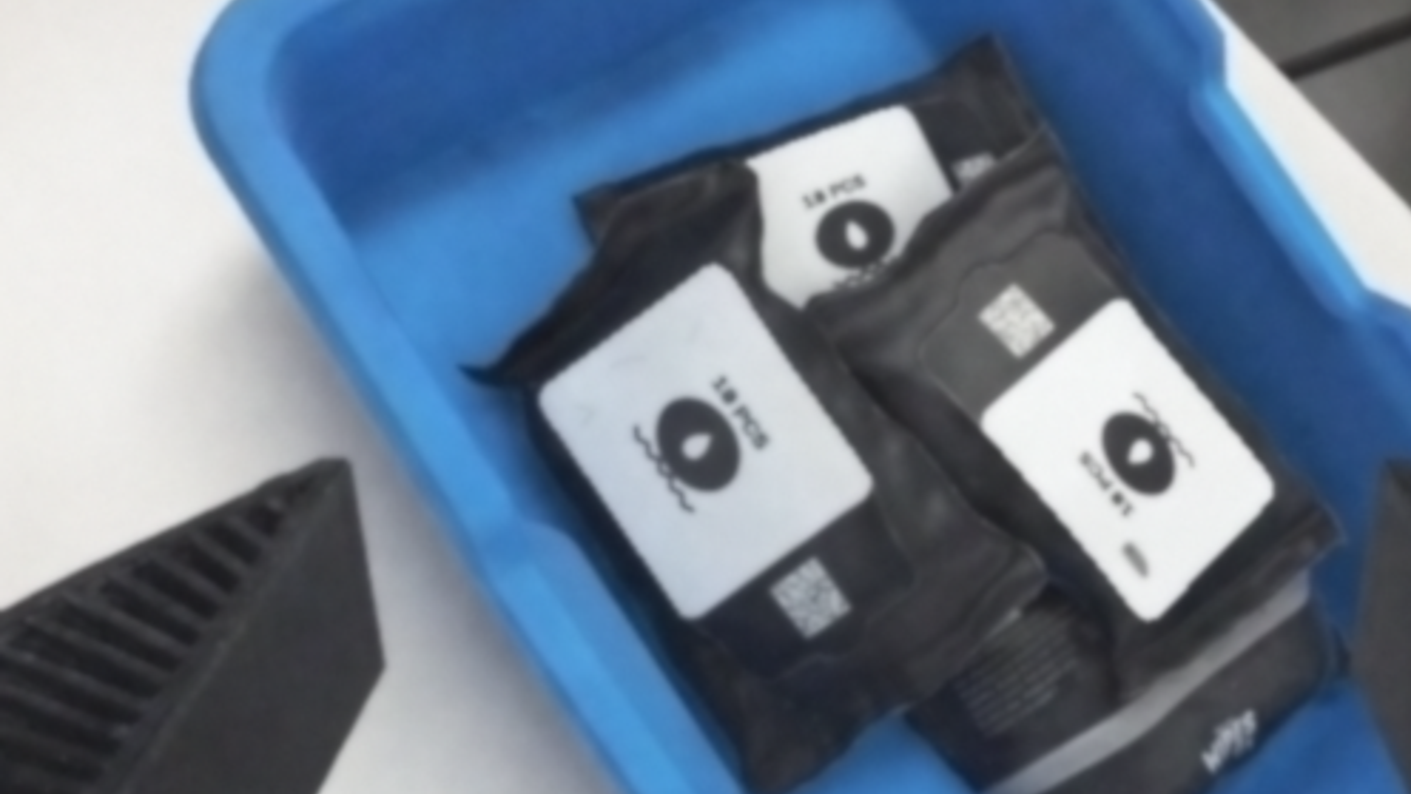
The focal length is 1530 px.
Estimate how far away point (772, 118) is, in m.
0.435
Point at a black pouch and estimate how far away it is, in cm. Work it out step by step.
Position in the image: (760, 439)
Opposite edges: (587, 259), (913, 705)
Apparent size = sqrt((913 - 587)**2 + (705 - 259)**2) = 552 px
Physical size ~ 13.2 cm
Distance from the camera = focal length * physical size / apparent size = 1530 * 13.2 / 552 = 36.6 cm
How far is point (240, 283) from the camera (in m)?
0.363
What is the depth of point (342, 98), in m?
0.338
